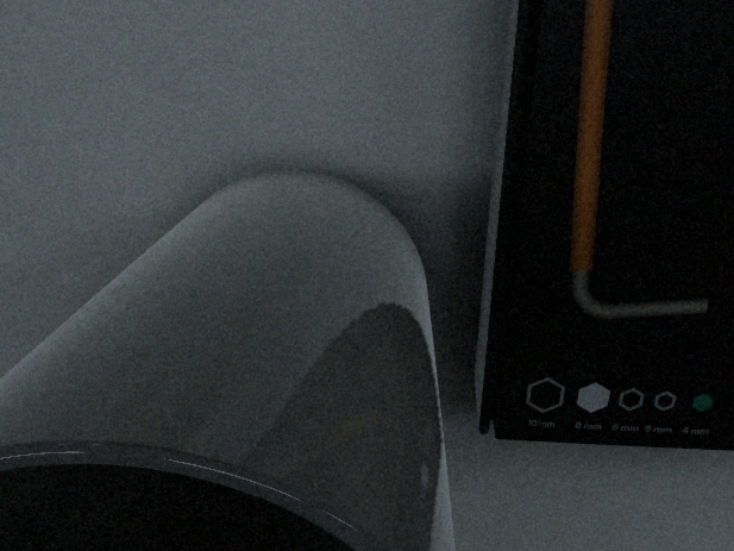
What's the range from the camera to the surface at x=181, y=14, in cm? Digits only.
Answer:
18.8
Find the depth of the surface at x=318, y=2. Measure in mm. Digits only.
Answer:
184
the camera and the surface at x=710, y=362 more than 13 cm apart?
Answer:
yes
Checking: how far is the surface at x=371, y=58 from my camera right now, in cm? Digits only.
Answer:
18.8
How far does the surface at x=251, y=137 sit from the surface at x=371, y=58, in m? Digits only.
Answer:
0.036
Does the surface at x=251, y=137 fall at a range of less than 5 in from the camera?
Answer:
no
